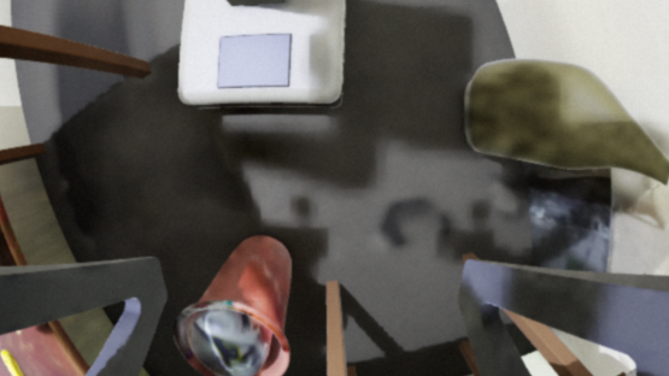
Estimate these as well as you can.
Along the tool's pointing axis, how far past the tip is point (9, 245), in cm?
Answer: 13.2 cm
Is point (9, 245) leftward or rightward of the gripper?
Answer: left
